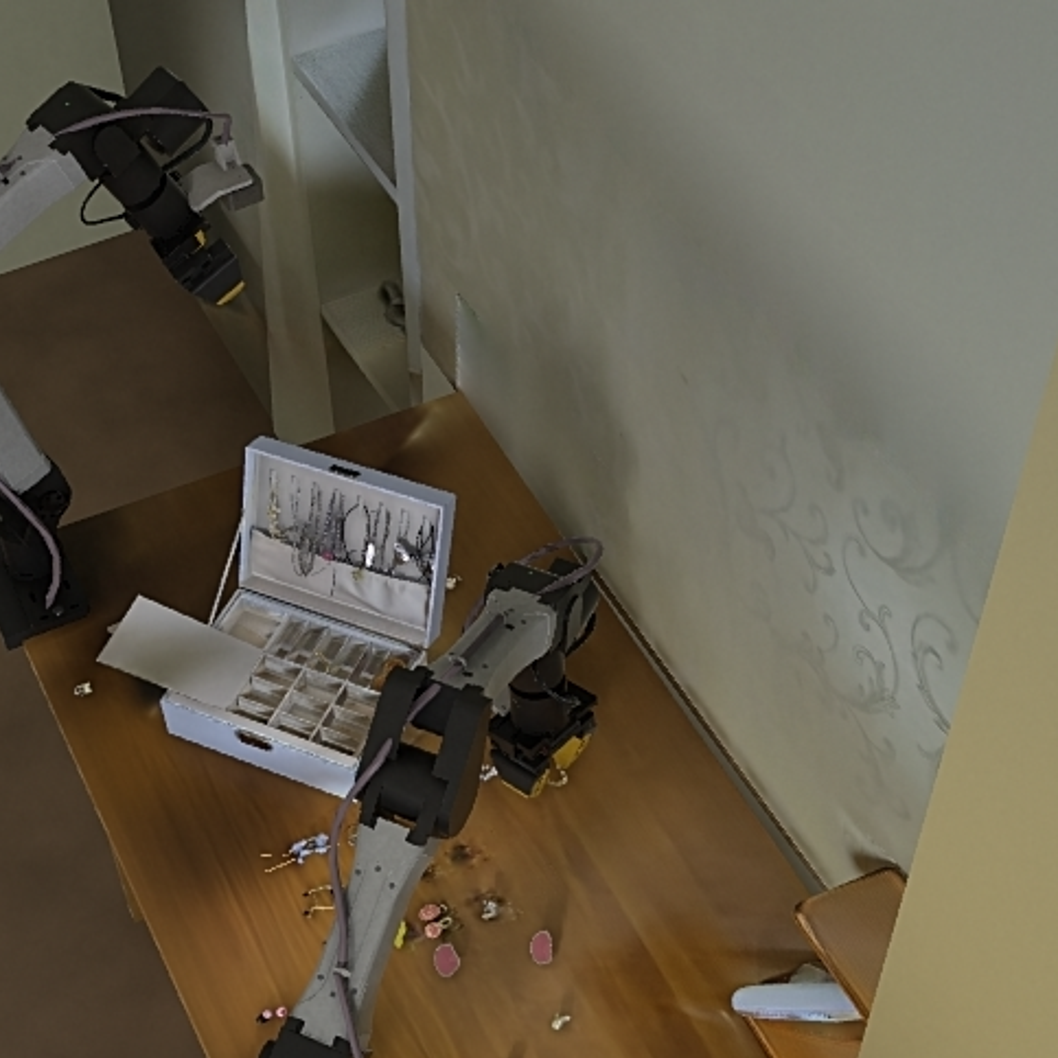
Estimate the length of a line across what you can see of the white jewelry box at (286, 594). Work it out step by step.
Physical span ≈ 32.6 cm
Edges: (227, 753), (337, 460)
Span in pixels = sqrt((337 - 227)^2 + (753 - 460)^2) = 313 px
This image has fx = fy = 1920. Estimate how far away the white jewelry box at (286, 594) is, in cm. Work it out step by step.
Distance = focal length * physical span / span in pixels = 1920 * 32.6 / 313 = 200.0 cm
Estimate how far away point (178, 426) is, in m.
3.430
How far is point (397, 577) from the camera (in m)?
2.032
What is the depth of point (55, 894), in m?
2.810
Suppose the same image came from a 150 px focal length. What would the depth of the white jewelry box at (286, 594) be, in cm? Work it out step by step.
Distance = focal length * physical span / span in pixels = 150 * 32.6 / 313 = 15.6 cm
